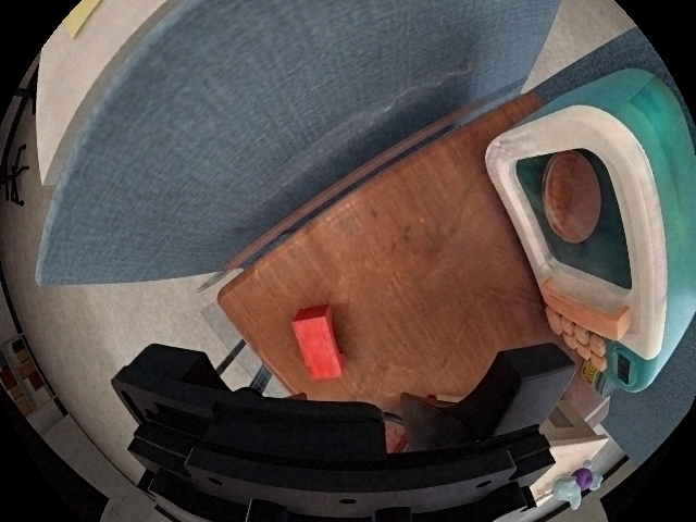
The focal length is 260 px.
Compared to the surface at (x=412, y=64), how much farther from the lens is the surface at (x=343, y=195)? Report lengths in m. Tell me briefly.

Roughly 0.209 m farther from the camera.

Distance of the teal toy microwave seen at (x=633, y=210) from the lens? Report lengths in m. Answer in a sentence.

That's 0.060 m.

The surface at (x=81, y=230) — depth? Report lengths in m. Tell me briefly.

0.106 m or so.

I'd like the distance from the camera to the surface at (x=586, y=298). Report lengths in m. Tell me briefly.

Looks like 0.131 m.

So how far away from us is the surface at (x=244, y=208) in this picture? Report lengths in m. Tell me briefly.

Depth: 0.239 m.

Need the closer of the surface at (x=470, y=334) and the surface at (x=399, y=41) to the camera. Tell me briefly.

Looks like the surface at (x=399, y=41).

